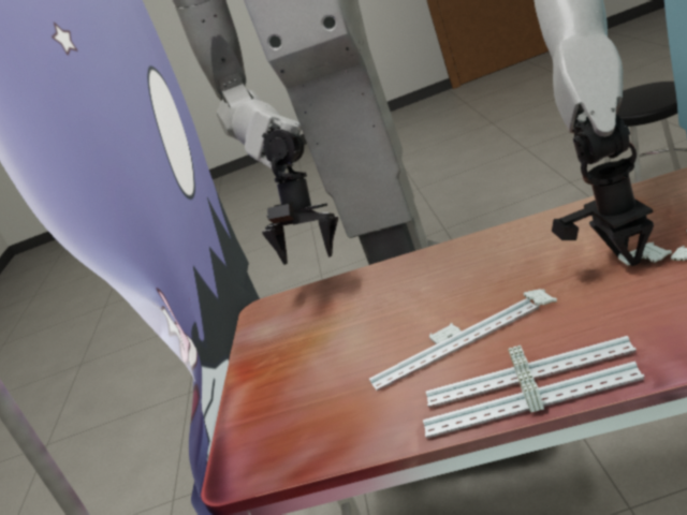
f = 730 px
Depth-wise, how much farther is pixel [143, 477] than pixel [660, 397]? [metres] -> 1.51 metres
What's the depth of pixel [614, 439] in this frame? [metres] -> 1.89 metres
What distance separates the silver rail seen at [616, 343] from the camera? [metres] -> 1.03 metres
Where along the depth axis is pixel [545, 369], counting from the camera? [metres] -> 1.04 metres
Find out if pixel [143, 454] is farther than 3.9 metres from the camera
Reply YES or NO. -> NO
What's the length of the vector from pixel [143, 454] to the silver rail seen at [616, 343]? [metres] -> 1.96 metres
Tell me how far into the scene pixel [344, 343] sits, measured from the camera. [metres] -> 1.29 metres
